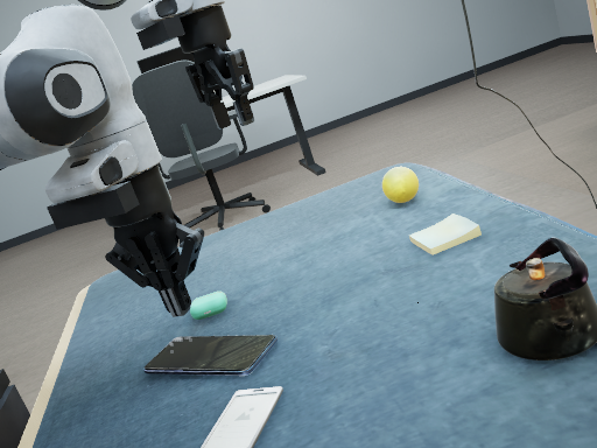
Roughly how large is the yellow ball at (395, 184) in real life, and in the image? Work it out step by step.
Real span: about 6.0 cm
Edge pixels: (382, 184), (418, 184)
Apparent span = 418 - 382 = 36 px
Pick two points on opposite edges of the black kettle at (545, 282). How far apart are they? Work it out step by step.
Real span: about 10.4 cm
Edge pixels: (545, 240), (545, 360)
Apparent span = 360 - 240 = 120 px
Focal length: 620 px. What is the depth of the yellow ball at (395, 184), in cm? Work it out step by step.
Distance = focal length * real span / apparent span = 620 * 6.0 / 36 = 103.3 cm
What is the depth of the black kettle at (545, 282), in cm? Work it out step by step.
Distance = focal length * real span / apparent span = 620 * 10.4 / 120 = 53.7 cm
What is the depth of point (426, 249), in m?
0.85
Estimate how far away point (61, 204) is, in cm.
62.4
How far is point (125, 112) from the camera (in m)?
0.64
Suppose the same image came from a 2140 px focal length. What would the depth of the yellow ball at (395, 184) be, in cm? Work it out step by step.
Distance = focal length * real span / apparent span = 2140 * 6.0 / 36 = 356.7 cm
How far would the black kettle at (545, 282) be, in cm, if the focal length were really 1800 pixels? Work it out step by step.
Distance = focal length * real span / apparent span = 1800 * 10.4 / 120 = 156.0 cm
